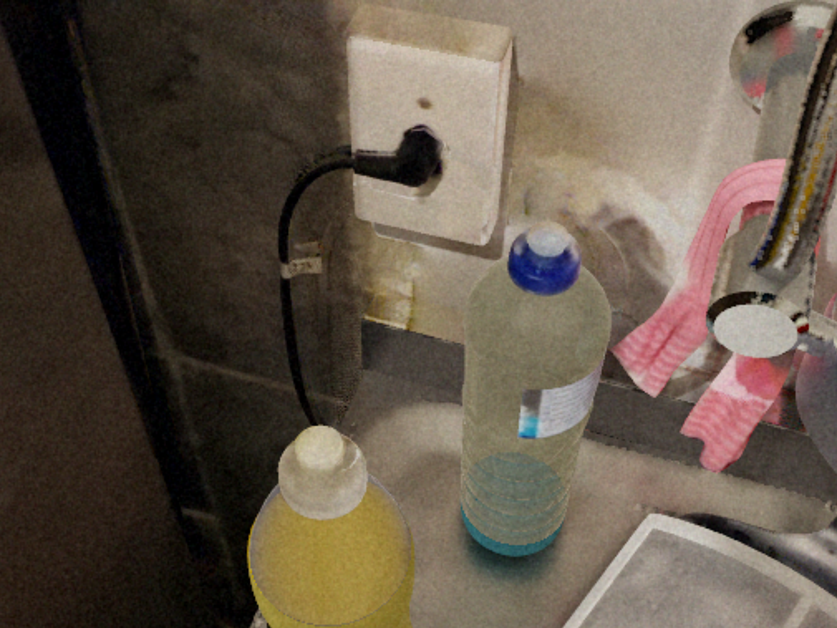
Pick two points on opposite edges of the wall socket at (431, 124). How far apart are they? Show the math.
Actual span: about 7.4 cm
Edges: (349, 117), (505, 131)
Span in pixels = sqrt((505 - 349)^2 + (131 - 117)^2) = 157 px
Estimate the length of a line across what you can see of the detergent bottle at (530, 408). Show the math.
Actual span: about 5.7 cm
Edges: (462, 399), (589, 416)
Span in pixels = sqrt((589 - 462)^2 + (416 - 399)^2) = 128 px
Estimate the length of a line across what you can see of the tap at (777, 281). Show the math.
Actual span: about 3.1 cm
Edges: (716, 269), (813, 289)
Span in pixels = sqrt((813 - 716)^2 + (289 - 269)^2) = 99 px
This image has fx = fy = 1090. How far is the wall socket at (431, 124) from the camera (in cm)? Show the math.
Depth = focal length * actual span / span in pixels = 1090 * 7.4 / 157 = 51.4 cm
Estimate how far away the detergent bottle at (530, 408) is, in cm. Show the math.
Depth = focal length * actual span / span in pixels = 1090 * 5.7 / 128 = 48.5 cm
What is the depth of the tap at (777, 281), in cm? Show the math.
Depth = focal length * actual span / span in pixels = 1090 * 3.1 / 99 = 34.1 cm
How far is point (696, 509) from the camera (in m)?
0.588
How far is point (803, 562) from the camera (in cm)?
53.3
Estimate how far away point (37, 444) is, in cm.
48.8
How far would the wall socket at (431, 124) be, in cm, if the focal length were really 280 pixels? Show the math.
Depth = focal length * actual span / span in pixels = 280 * 7.4 / 157 = 13.2 cm
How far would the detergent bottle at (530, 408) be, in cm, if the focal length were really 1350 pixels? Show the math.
Depth = focal length * actual span / span in pixels = 1350 * 5.7 / 128 = 60.1 cm
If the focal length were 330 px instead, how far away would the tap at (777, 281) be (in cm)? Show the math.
Depth = focal length * actual span / span in pixels = 330 * 3.1 / 99 = 10.3 cm
